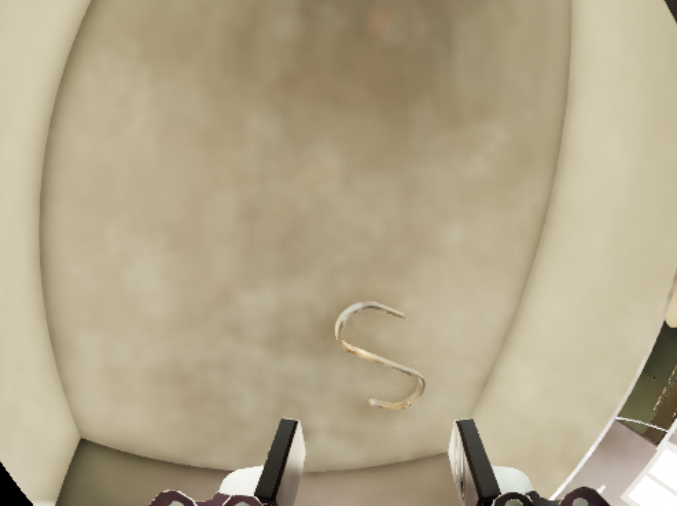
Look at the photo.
Sideways, where's the surface at 403,272 compared to the fingertips? [centimetres] Tell me briefly.
=> It comes to 1.1cm to the right.
How far forward, along the gripper's axis, is the metal hook from the tips of the jaws? [centimetres] Tell me briefly.
=> 2.9cm from the fingertips.
how do i move the hand so it points straight at the metal hook, left/right and up/down
[centimetres] Tell me briefly.
=> 0.1cm to the right and 4.3cm up, roughly.
Which direction, left or right, aligns the end effector with the surface at 545,449? Tell me briefly.
=> I'm going with right.
